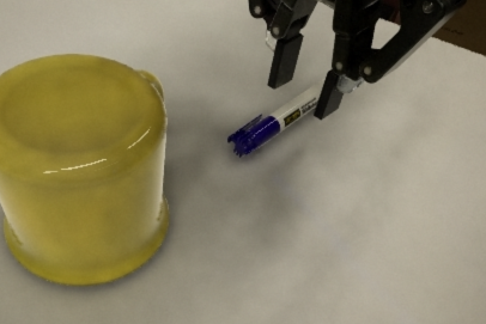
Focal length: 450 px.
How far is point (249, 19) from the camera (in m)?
0.44
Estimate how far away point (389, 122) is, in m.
0.36
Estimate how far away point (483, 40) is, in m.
1.38
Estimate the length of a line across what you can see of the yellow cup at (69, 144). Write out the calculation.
Actual span ≈ 12.0 cm
Opposite edges: (68, 53), (71, 285)
Span in pixels = √((71 - 68)² + (285 - 53)²) = 232 px
